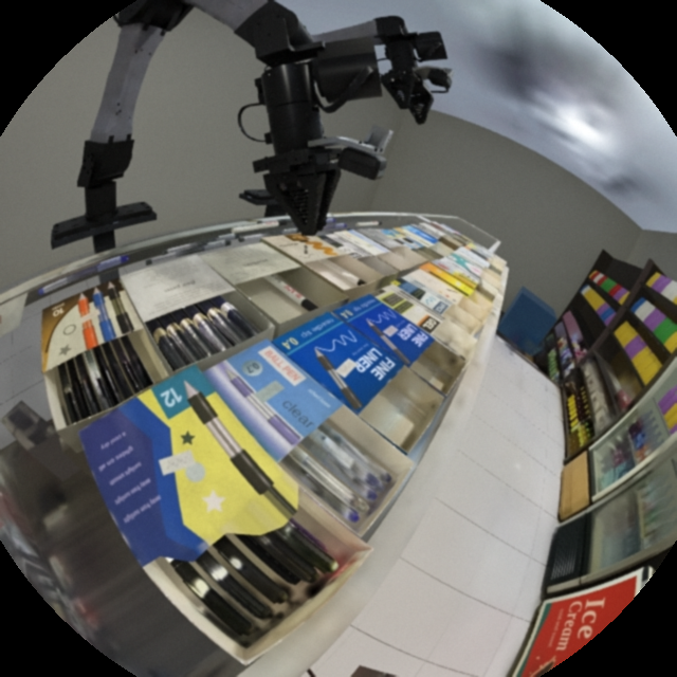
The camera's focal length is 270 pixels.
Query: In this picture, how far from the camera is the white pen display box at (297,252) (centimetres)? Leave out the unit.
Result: 34.6
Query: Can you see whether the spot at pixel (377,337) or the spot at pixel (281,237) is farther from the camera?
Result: spot at pixel (281,237)
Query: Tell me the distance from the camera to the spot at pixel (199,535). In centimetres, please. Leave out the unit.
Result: 9.7
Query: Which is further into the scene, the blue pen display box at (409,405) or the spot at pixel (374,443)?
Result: blue pen display box at (409,405)
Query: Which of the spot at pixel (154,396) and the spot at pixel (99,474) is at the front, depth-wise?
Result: spot at pixel (99,474)
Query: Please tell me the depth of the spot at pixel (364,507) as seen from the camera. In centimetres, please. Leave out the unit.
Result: 15.0
